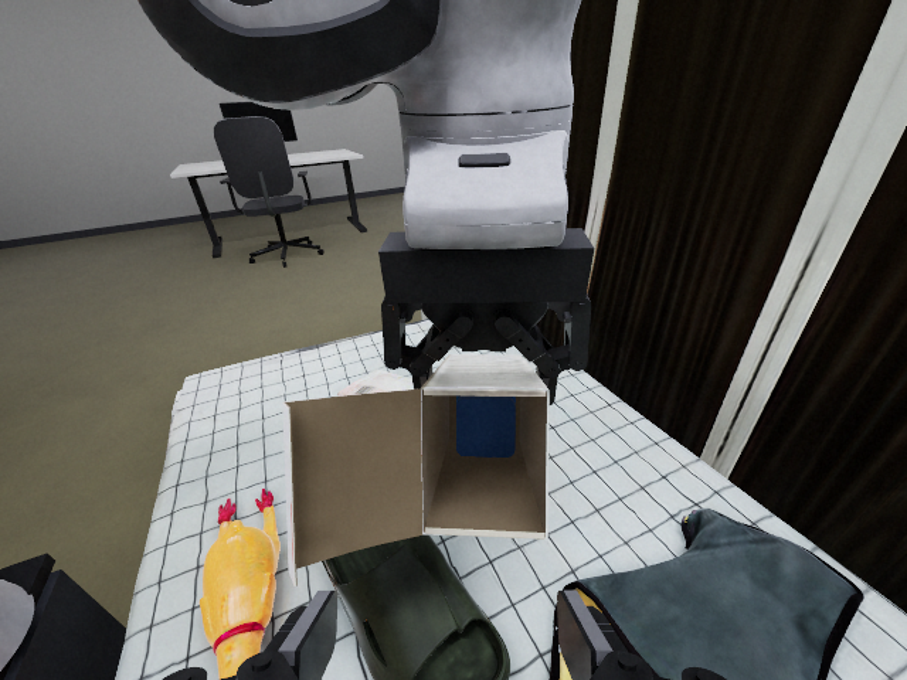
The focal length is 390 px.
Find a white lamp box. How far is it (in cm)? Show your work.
Location: (398, 445)
Edge pixels: (286, 486), (548, 437)
Apparent span = √((548 - 286)² + (486 - 437)²) = 267 px
Physical span ≈ 17.1 cm
Distance = focal length · physical span / apparent span = 390 · 17.1 / 267 = 25.0 cm
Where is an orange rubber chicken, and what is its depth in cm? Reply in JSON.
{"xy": [228, 582], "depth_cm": 36.6}
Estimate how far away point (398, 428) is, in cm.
24.5
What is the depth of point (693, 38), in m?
0.640
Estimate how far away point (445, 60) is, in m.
0.156
